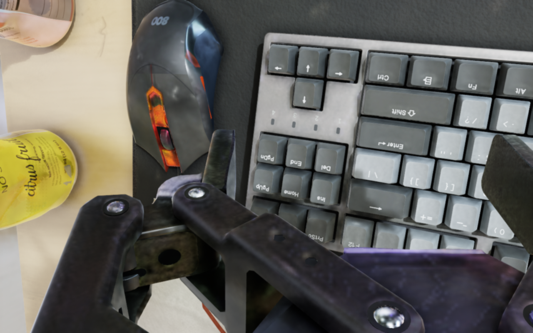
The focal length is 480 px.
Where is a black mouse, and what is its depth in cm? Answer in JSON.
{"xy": [175, 125], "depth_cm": 32.5}
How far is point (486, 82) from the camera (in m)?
0.255
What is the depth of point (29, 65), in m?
0.402
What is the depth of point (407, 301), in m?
0.089
